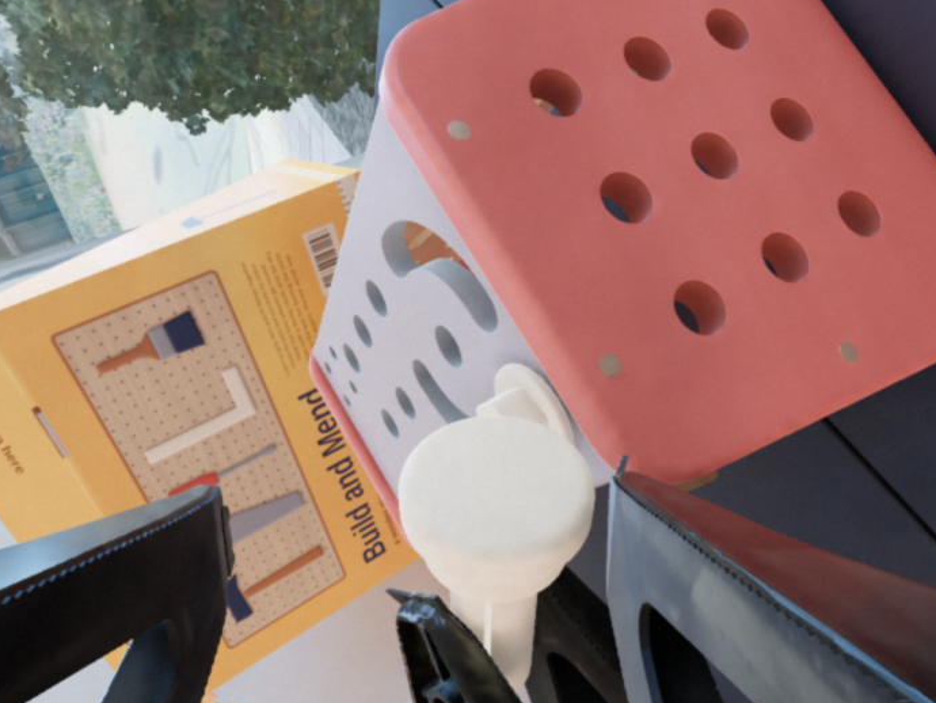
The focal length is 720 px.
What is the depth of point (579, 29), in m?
0.206
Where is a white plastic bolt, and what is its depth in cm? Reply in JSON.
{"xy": [482, 527], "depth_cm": 9.0}
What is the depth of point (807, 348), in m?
0.193
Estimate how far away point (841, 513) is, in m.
0.337
